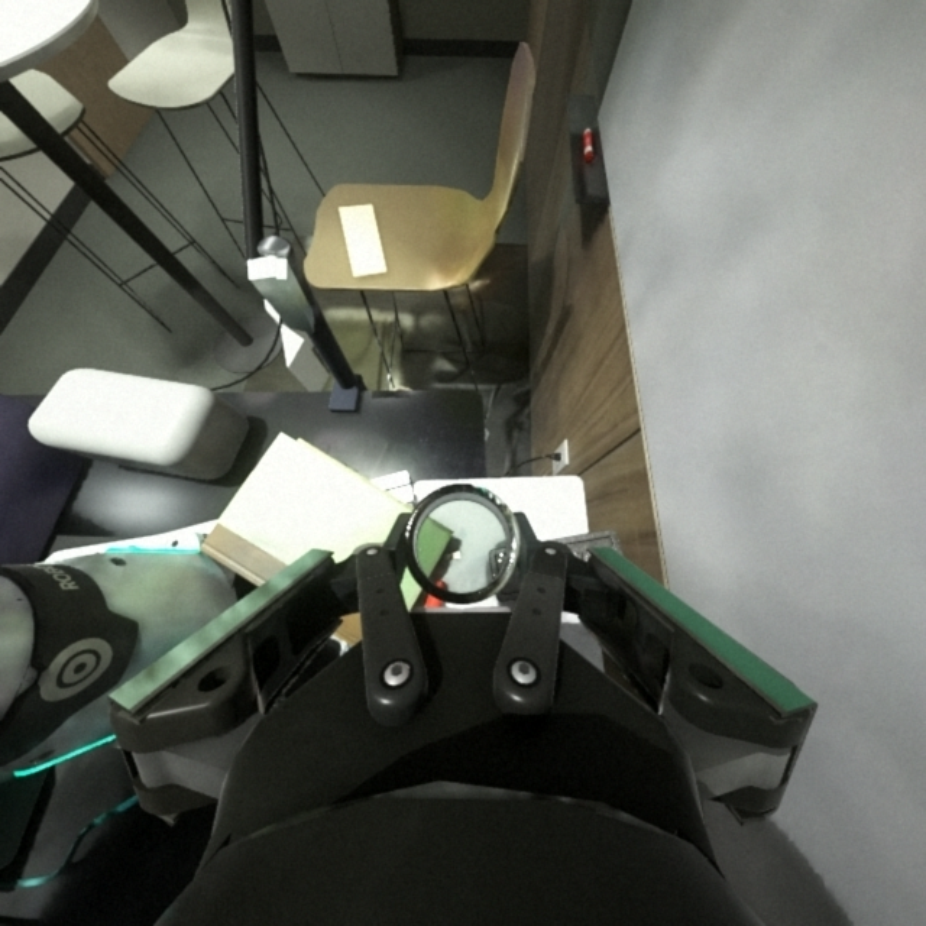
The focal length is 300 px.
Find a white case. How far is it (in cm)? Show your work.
Position in the image: (103, 405)
Opposite edges: (131, 467), (147, 377)
Span in the image = sqrt((147 - 131)**2 + (467 - 377)**2) = 91 px
Real span ~ 11.0 cm
Depth = focal length * real span / span in the image = 300 * 11.0 / 91 = 36.3 cm
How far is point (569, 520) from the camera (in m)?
0.320
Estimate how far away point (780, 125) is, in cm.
30.5
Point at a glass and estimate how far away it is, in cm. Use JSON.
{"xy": [470, 553], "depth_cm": 19.1}
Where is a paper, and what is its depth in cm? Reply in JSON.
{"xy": [359, 240], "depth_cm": 81.3}
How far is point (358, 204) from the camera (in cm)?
86.7
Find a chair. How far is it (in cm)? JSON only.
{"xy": [449, 251], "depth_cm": 81.5}
